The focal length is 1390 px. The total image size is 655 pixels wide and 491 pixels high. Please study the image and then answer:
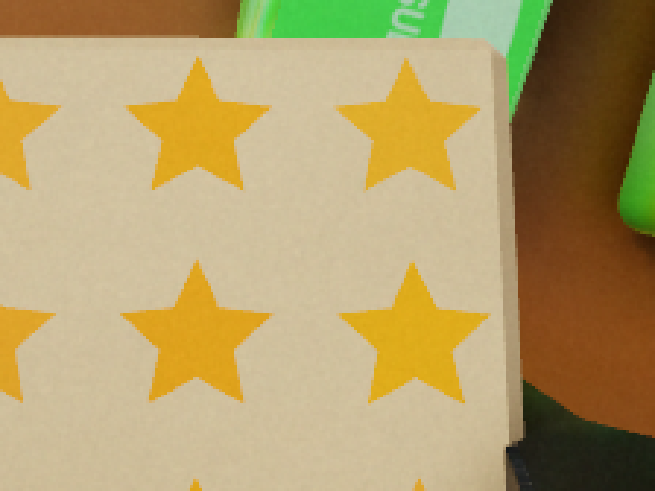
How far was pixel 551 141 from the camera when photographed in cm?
25.4

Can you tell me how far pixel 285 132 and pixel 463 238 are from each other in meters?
0.017

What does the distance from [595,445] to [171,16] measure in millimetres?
139

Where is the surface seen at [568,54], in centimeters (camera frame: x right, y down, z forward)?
(4.3, -3.4, 25.2)

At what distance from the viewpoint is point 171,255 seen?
0.371 feet

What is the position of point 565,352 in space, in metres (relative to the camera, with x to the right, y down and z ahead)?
(0.044, 0.020, 0.262)

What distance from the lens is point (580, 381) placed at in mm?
264

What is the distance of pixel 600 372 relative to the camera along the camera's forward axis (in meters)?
0.264

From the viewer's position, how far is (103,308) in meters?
0.112

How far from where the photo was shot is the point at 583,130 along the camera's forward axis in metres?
0.255

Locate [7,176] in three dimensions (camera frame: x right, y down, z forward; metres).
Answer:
(-0.027, -0.006, 0.114)

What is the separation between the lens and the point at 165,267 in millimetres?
113

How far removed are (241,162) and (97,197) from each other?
1.2cm

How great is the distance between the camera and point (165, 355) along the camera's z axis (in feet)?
0.365

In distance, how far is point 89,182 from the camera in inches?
4.49
